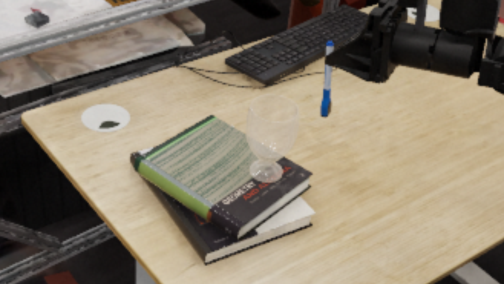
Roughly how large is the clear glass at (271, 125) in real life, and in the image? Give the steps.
Physical size ≈ 14.9 cm
Endpoints: (271, 93), (271, 182)
Apparent size = 182 − 93 = 89 px
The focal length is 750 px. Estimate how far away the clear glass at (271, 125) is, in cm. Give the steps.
Depth = focal length × physical size / apparent size = 750 × 14.9 / 89 = 125.6 cm
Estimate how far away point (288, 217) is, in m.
1.26
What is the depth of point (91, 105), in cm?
149.5
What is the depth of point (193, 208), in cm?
122.9
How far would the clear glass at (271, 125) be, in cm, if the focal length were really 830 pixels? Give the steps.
Depth = focal length × physical size / apparent size = 830 × 14.9 / 89 = 139.0 cm
